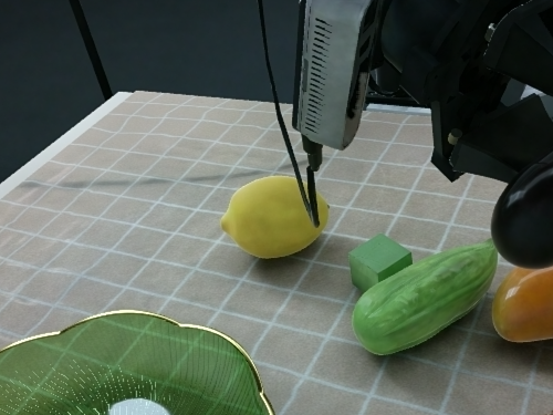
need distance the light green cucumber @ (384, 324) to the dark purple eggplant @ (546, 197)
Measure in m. Approx. 0.192 m.
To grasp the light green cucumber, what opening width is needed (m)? Approx. 0.050 m.
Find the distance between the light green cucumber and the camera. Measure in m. Approx. 0.424 m.
